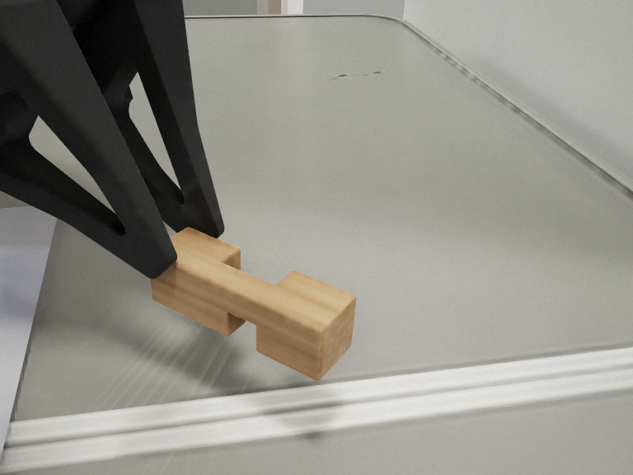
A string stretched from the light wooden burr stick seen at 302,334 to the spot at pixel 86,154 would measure 2.9 in.
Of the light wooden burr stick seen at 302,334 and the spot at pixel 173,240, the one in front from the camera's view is the light wooden burr stick seen at 302,334.
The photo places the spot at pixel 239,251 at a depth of 7.5 in.
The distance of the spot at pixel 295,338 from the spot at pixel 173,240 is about 2.1 in.
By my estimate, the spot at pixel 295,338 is 6.6 in from the camera.
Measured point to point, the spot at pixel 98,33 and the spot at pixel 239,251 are 3.1 in apart.
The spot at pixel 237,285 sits 6.9 in from the camera.
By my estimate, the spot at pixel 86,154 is 6.6 in from the camera.
